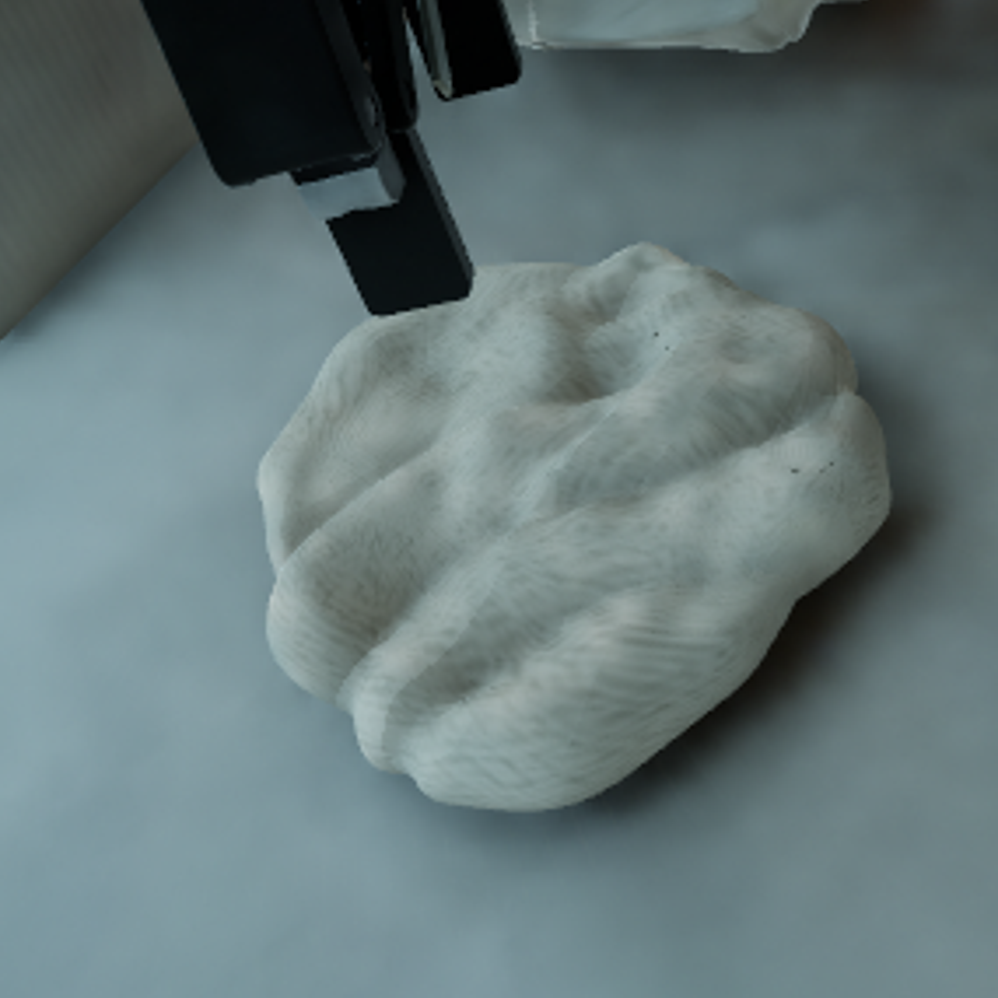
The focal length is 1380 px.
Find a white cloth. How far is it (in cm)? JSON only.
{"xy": [548, 625], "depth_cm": 30.7}
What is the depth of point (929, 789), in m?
0.276
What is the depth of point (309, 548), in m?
0.330
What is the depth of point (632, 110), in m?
0.489
